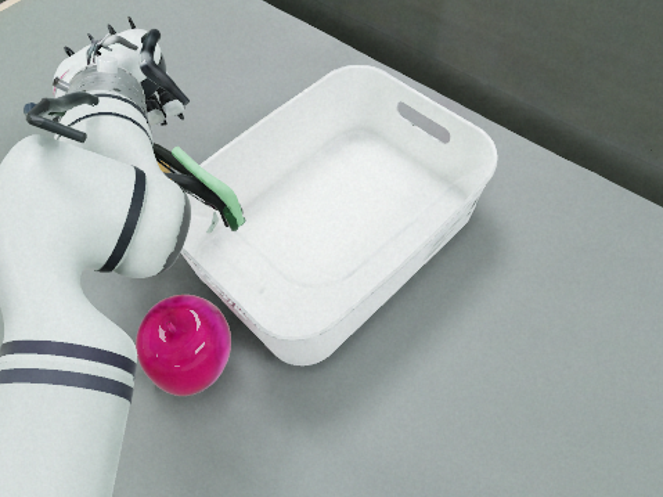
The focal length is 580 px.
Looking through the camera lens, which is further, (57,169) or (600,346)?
(600,346)

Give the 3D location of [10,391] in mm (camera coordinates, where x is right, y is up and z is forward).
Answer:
(-128, -56, 228)

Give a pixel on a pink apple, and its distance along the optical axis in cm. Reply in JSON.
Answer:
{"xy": [198, 352], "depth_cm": 46.2}

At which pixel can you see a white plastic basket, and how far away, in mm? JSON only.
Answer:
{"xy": [339, 159], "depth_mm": 645}

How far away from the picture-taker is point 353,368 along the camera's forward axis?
0.516 m

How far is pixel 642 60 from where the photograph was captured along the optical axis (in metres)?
0.709

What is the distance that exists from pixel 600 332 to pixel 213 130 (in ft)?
1.525

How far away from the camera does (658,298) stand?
0.542m

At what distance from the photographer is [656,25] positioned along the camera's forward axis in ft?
2.195

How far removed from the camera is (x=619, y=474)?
46.3cm

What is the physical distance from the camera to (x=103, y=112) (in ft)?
1.097

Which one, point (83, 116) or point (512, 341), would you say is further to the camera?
point (512, 341)

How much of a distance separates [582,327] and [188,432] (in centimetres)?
35.8

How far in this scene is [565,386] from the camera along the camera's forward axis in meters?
0.501

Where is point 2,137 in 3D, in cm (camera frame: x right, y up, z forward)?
(-40.7, 13.7, 69.1)

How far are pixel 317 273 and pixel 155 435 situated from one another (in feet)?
0.671

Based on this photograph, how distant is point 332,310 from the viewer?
1.788 ft

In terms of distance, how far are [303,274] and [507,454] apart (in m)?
0.236

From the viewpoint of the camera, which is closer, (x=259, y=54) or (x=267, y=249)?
(x=267, y=249)
